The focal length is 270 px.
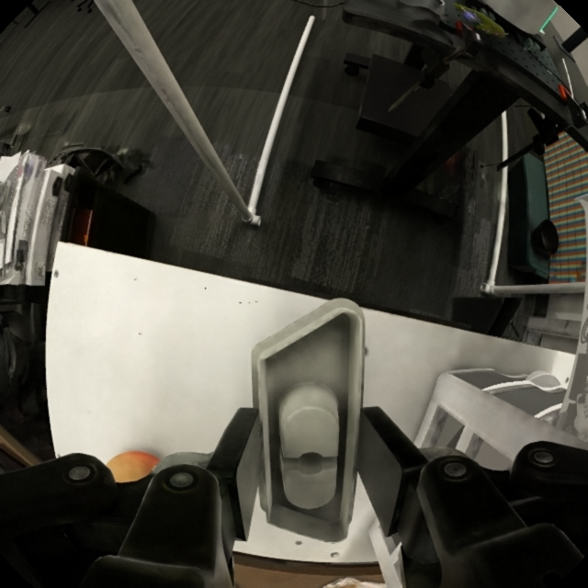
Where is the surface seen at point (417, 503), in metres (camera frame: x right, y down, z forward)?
(0.023, 0.039, 0.035)

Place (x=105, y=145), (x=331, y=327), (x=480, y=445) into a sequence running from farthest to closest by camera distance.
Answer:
(x=105, y=145), (x=480, y=445), (x=331, y=327)

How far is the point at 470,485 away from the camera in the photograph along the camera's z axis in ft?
0.094

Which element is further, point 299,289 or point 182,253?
point 182,253

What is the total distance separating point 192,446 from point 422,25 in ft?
1.912

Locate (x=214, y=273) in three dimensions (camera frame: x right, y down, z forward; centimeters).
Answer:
(-31.6, -8.2, 104.2)

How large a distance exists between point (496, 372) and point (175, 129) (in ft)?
4.654

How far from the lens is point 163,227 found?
1040 mm

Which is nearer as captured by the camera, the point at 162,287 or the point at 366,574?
the point at 162,287

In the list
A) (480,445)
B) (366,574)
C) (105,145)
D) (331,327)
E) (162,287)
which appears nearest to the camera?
(331,327)

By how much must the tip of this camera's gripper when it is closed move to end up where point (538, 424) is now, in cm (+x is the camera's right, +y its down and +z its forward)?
(12.3, 2.3, 0.9)

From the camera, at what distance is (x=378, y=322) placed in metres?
0.200

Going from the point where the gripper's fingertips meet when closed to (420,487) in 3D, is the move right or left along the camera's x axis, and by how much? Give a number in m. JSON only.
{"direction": "right", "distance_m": 0.017}

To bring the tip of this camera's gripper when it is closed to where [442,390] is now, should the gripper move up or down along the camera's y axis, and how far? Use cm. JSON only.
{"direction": "down", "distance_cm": 3.4}

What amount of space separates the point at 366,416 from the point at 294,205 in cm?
104.8

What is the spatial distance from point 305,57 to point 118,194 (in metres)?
1.154

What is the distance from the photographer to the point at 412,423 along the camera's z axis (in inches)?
7.90

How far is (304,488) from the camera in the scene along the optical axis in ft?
0.214

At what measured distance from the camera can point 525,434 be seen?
3.62 inches

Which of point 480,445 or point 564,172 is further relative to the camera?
point 564,172

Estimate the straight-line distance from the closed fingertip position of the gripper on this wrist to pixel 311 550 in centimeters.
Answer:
26.5

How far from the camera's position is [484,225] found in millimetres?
1046

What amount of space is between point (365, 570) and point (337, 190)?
3.899 ft

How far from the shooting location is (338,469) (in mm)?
81

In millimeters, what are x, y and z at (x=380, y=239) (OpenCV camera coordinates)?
(352, -222, 1044)

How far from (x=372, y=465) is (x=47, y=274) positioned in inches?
32.93

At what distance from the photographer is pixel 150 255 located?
3.396 feet
